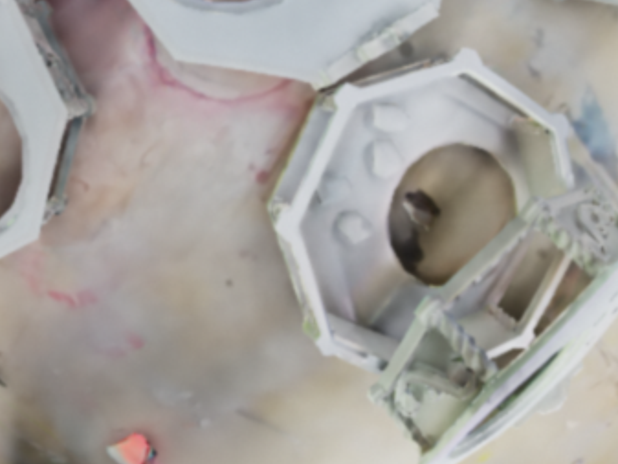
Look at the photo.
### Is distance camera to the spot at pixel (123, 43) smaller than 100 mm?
no

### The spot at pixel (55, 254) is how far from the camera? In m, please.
0.200 m

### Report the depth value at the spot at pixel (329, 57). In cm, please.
15.0 cm

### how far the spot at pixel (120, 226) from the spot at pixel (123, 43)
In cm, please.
7.8 cm

